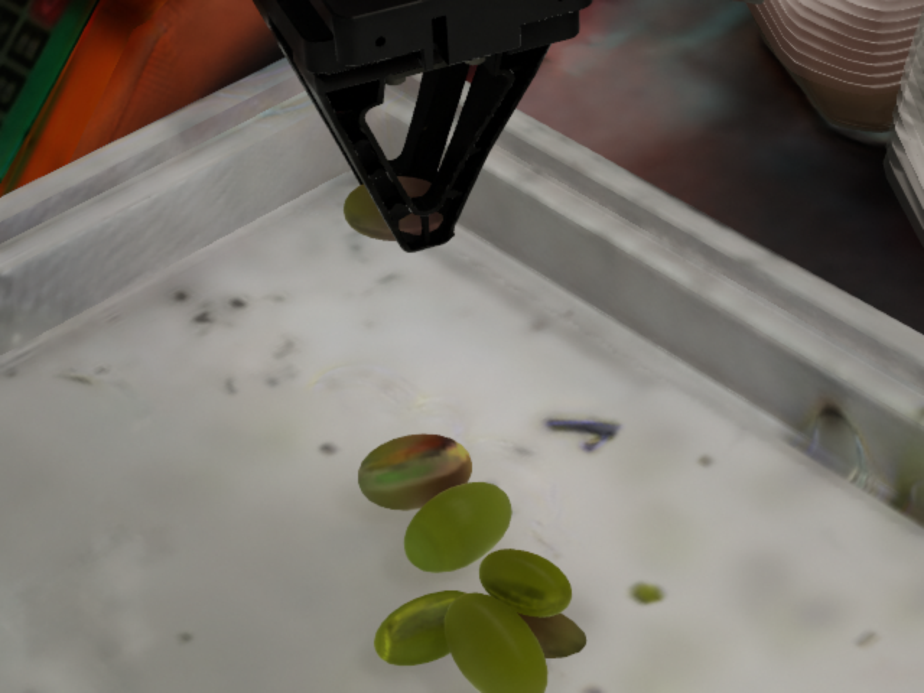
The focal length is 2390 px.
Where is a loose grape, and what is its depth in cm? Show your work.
Position in the image: (521, 588)
Edge pixels: (482, 560), (568, 604)
Span in the image = sqrt((568 - 482)**2 + (604 - 560)**2) = 97 px
Real span ~ 2.5 cm
Depth = focal length * real span / span in the image = 2390 * 2.5 / 97 = 61.6 cm
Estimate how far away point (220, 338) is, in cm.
71.0
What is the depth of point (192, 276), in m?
0.734
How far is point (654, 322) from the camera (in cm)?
69.1
